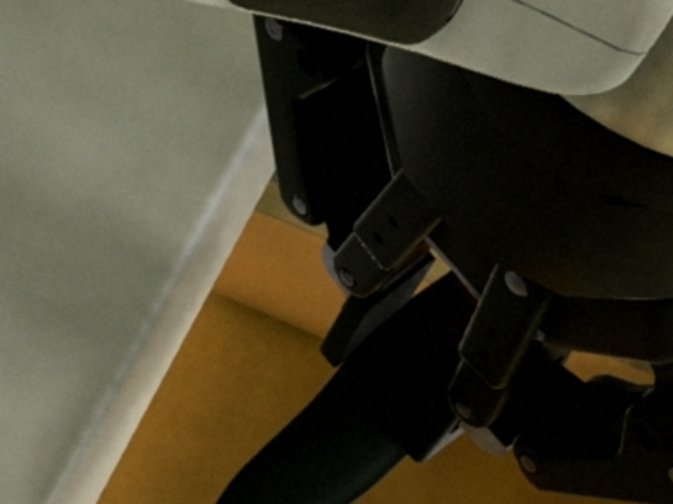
- Estimate depth: pixel (73, 241). Roughly is fine.
- 46 cm
- Any idea how far pixel (670, 149) is from the kitchen knife at (264, 490)? Roughly is fine.
- 19 cm
- Please tell me the depth of the kitchen knife at (264, 490) as seen from the camera. Roughly is fine.
- 39 cm
- Is pixel (520, 22) nearer than 11 cm to the camera or not? (Y/N)
- N
- What's the spatial distance between pixel (562, 387) and pixel (73, 241)? Roughly is fine.
- 17 cm
- How far is pixel (342, 262) to pixel (606, 250)? Roughly is fine.
- 11 cm
- Camera-to-pixel (670, 149) range? Roughly is fine.
- 22 cm
- Is pixel (606, 250) more in the foreground than pixel (562, 387)? (Y/N)
- Y
